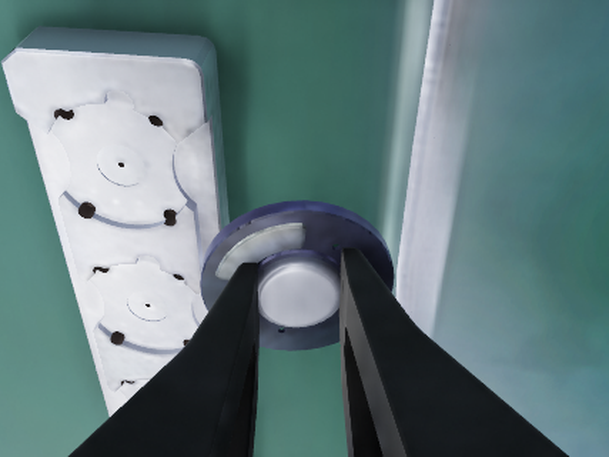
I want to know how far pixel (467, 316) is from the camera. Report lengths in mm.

205 mm

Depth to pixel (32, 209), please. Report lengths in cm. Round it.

20 cm

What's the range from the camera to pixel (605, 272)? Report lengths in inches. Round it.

7 in

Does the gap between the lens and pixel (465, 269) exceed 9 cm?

Yes

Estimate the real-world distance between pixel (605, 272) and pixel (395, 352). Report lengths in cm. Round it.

12 cm

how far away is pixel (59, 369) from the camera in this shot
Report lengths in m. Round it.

0.25 m

